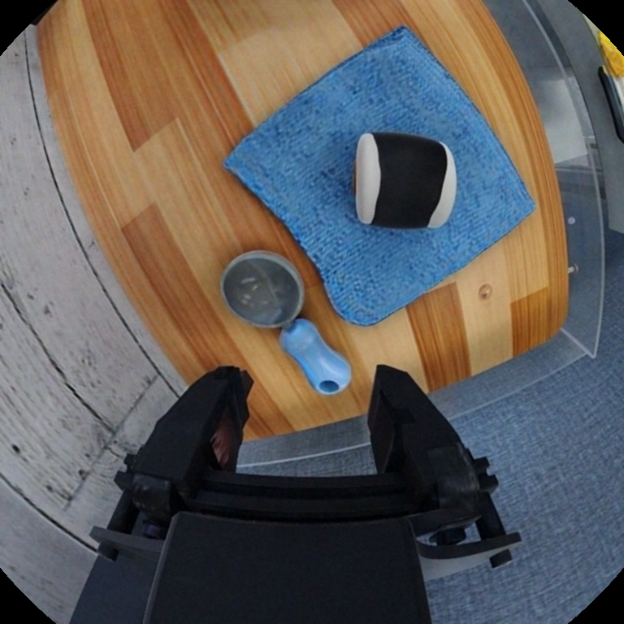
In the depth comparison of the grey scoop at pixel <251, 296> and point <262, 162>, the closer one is point <262, 162>.
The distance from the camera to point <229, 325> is 14.5 cm.
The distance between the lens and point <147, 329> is 15.0 cm.
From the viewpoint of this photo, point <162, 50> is 8.0 cm away.
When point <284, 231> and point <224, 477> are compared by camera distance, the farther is point <284, 231>.
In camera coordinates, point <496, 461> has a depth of 14.6 cm.
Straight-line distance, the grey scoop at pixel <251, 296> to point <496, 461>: 19.6 cm.
